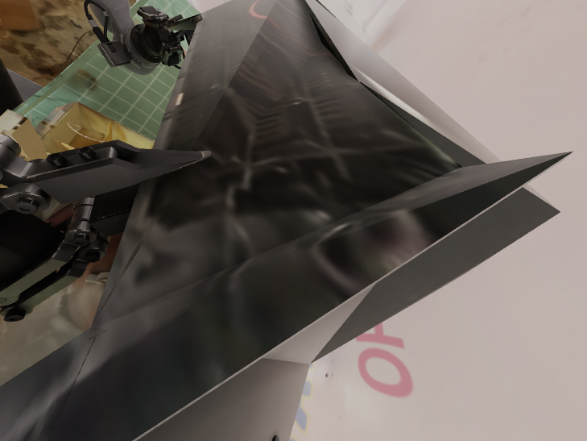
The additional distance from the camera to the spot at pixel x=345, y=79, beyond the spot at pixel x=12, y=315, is 53 millimetres.
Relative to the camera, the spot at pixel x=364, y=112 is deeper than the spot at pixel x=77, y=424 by 70 millimetres.
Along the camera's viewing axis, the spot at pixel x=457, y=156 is 168 millimetres out.
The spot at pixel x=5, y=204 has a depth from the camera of 72 millimetres.
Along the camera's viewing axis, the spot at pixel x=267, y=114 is 135 millimetres out.
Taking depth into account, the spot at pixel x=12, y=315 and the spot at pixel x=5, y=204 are 64 millimetres apart.
